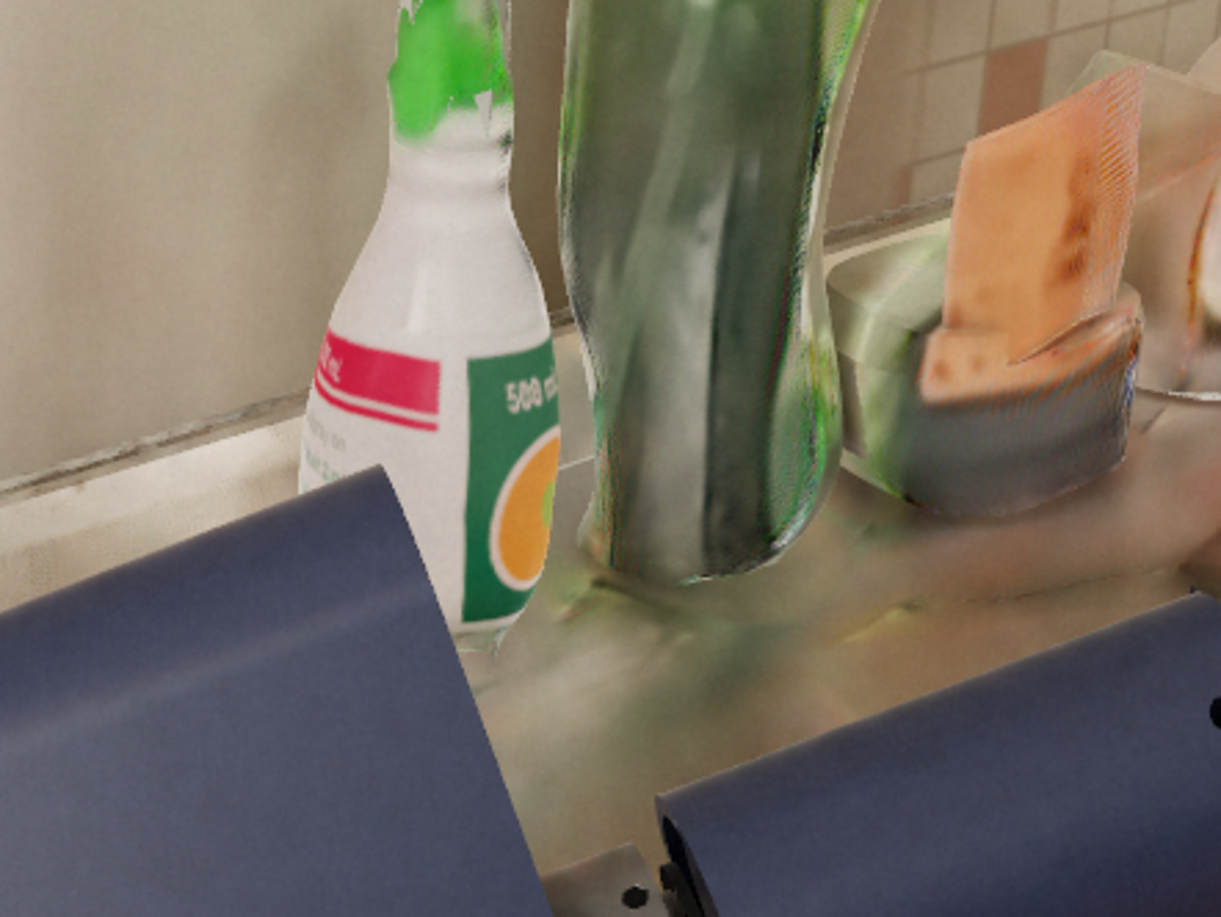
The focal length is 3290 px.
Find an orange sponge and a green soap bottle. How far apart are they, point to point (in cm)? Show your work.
Orange sponge: at (984, 346), depth ~ 101.9 cm
Green soap bottle: at (669, 150), depth ~ 93.6 cm
Gap across the image ~ 12.1 cm
Depth gap = 101.9 - 93.6 = 8.3 cm
Distance = sqrt(gap across the image**2 + depth gap**2) = sqrt(12.1**2 + 8.3**2) = 14.7 cm
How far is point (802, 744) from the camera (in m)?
0.465
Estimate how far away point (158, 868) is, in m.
0.438
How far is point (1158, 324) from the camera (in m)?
1.134
